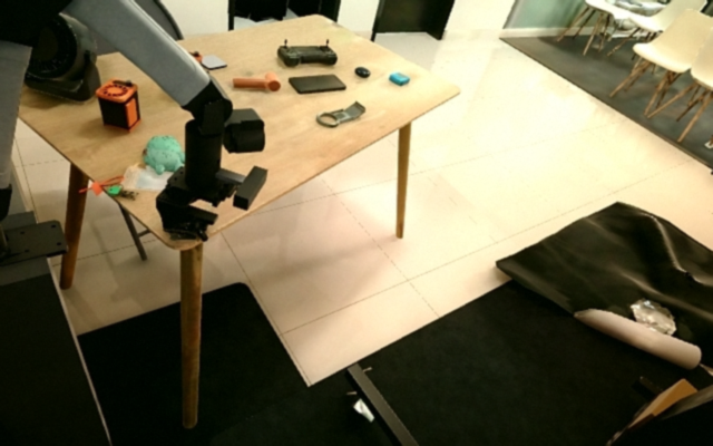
Estimate the distance from the camera to the handheld controller.
a) 88 centimeters
b) 147 centimeters
c) 53 centimeters
-> b
Which is nearer to the camera, would you say: the power bank or the teal plush keychain?
a) the teal plush keychain
b) the power bank
-> a
how big is the mini fan at (124, 115) lengthwise
a) 20 centimeters
b) 35 centimeters
c) 11 centimeters
d) 63 centimeters
-> c
